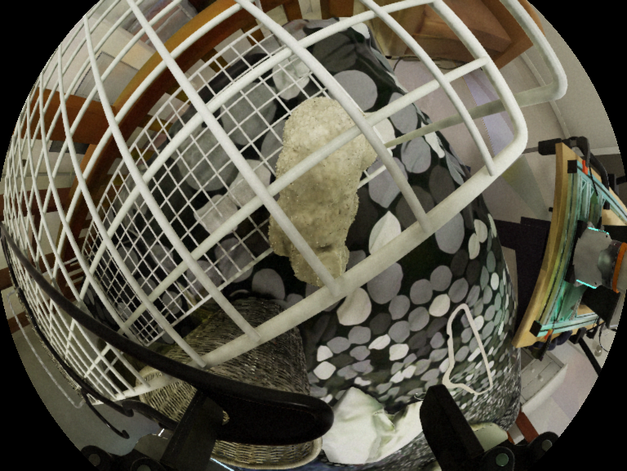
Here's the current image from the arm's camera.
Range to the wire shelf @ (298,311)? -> The camera is separated from the wire shelf @ (298,311) by 55 millimeters.
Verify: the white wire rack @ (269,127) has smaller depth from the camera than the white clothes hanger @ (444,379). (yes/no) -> Yes.
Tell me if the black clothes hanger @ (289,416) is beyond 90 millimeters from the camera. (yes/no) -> No.
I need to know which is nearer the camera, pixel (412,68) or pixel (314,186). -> Of pixel (412,68) and pixel (314,186), the one in front from the camera's view is pixel (314,186).
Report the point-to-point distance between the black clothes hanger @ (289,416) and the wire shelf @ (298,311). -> As the crow flies, the black clothes hanger @ (289,416) to the wire shelf @ (298,311) is 46 millimeters.
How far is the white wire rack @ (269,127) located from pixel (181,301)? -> distance from the white wire rack @ (269,127) to pixel (181,301) is roughly 528 millimeters
